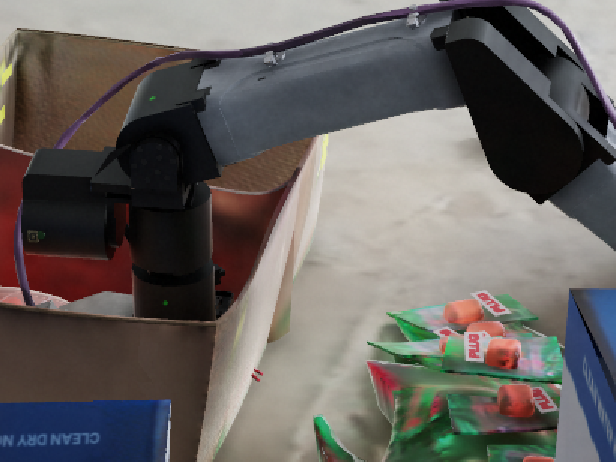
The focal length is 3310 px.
depth reading for the point at 184,78: 2.21 m
depth reading for the point at 499,87: 2.12 m
nearer of the point at 229,168 and the point at 95,368: The point at 95,368
the point at 532,149 observed depth: 2.14 m
estimated 3D distance, the point at 532,149 to the point at 298,93: 0.16 m
